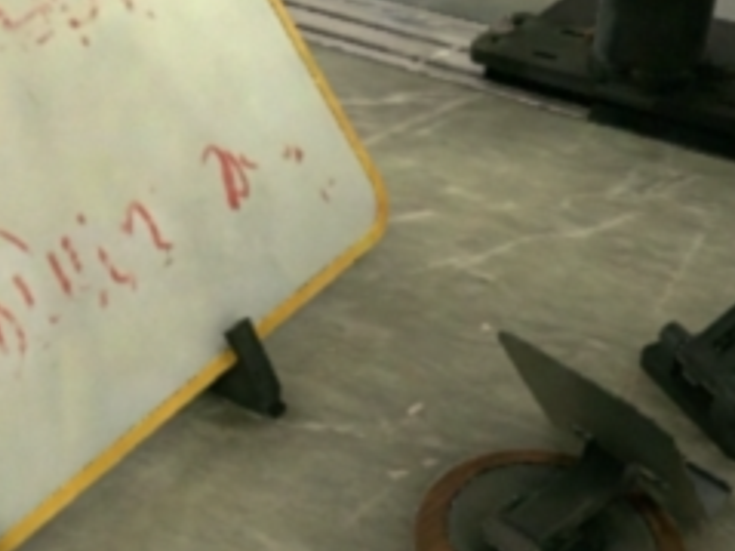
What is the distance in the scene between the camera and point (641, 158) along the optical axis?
734 millimetres

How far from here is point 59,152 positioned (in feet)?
1.608

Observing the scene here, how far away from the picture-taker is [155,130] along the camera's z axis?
0.528 m

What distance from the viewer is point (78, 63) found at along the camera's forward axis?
507 mm

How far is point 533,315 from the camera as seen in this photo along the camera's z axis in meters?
0.607

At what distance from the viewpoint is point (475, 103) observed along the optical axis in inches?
30.79

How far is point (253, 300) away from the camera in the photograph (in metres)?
0.545
